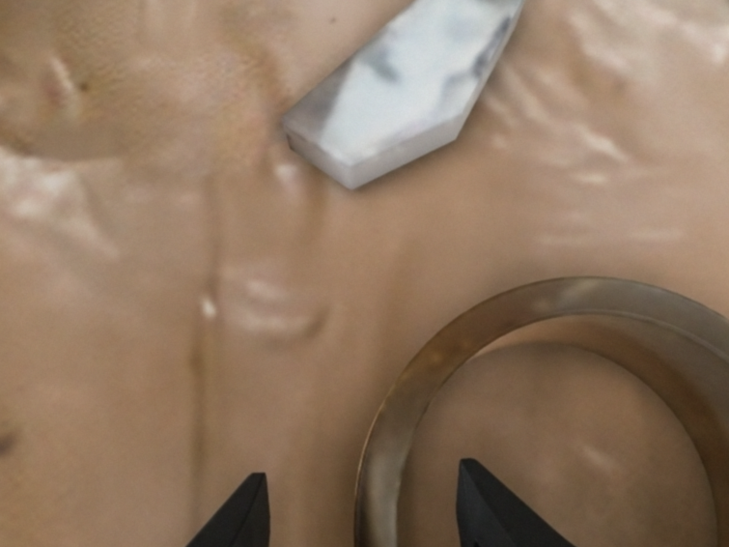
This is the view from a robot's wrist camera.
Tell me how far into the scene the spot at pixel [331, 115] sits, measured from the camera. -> 144 millimeters.
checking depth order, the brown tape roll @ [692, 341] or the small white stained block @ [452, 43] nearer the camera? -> The brown tape roll.
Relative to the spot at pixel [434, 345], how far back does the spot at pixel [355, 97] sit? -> 38 millimeters.
